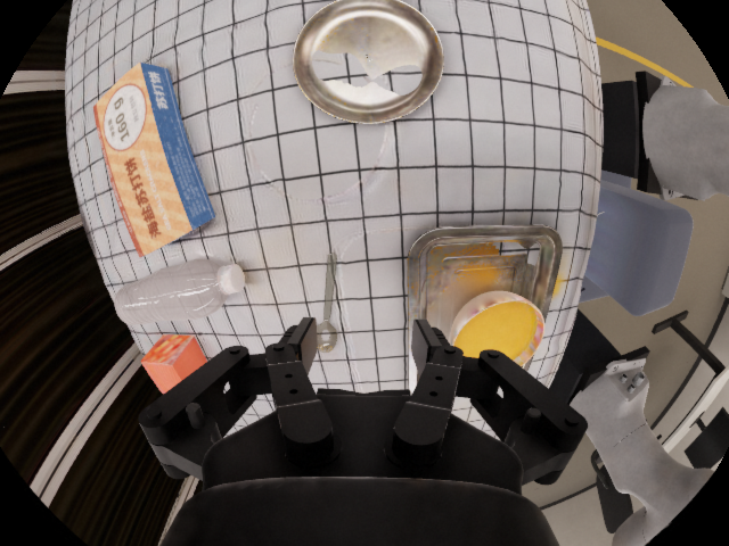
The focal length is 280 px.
Operator: The clear water bottle at pixel (166, 294) vs the silver dish at pixel (351, 27), which is nearer the lens?
Robot: the silver dish
Operator: What's the camera's distance to the surface at (532, 54)?
Robot: roughly 19.0cm
Operator: what is distance of the grey spoon at pixel (322, 348) to the camera
Robot: roughly 34.6cm
Operator: Camera distance of the surface at (218, 13)?
Robot: roughly 17.2cm
Operator: How far is the surface at (555, 171) from where the picture was taken?
Robot: roughly 24.5cm
Operator: Please tell me the depth of the surface at (182, 218) as seen from the camera.
Robot: roughly 23.0cm
